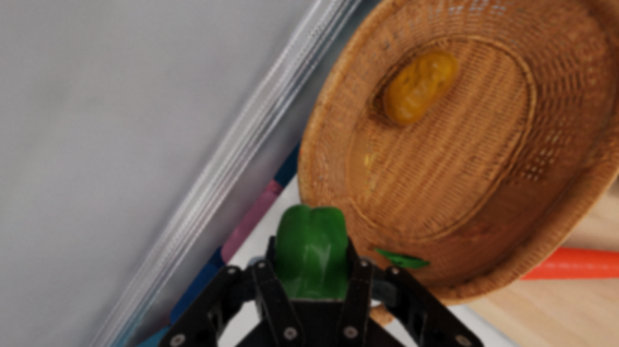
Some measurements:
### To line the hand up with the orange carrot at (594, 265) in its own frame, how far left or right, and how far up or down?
0.280 m to the right, then 0.032 m down

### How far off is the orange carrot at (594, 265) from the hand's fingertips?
About 0.282 m

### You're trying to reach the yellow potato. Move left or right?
Right

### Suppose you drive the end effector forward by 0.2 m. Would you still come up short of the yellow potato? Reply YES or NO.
NO

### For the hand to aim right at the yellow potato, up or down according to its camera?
Up

